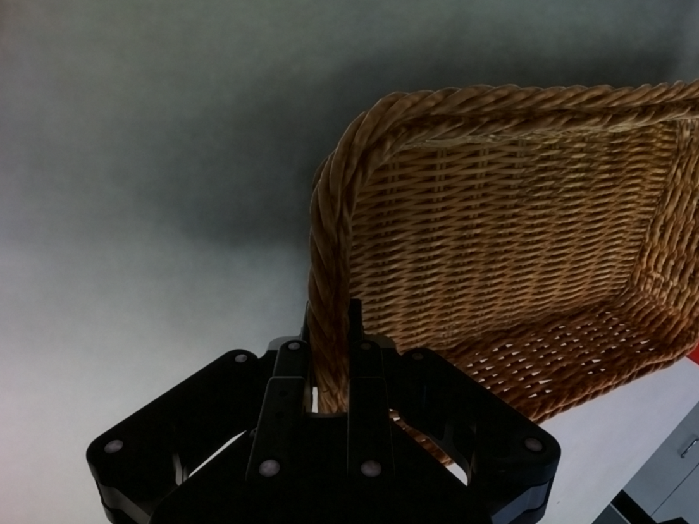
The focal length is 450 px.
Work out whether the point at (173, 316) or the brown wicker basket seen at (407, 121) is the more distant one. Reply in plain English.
The point at (173, 316), it's more distant.
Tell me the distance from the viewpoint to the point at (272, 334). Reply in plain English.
Roughly 24.6 cm.
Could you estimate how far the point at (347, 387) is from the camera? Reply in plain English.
Roughly 17.4 cm from the viewpoint.
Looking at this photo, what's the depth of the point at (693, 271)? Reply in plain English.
I'd estimate 30.6 cm.
